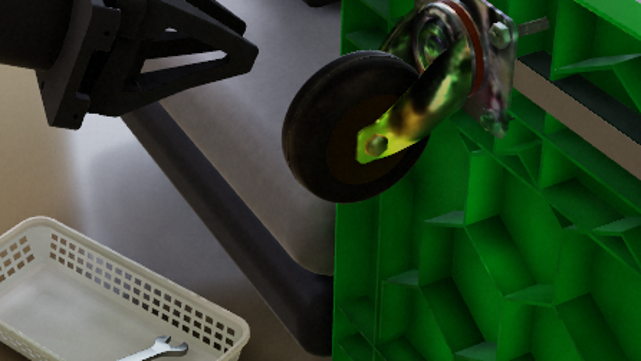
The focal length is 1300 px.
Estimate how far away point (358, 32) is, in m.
0.896
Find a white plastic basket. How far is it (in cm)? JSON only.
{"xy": [62, 341], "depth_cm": 116.7}
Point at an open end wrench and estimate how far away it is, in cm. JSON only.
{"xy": [157, 353], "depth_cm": 111.3}
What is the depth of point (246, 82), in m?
1.149
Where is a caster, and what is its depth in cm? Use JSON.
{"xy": [368, 133], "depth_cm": 74.0}
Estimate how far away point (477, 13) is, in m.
0.740
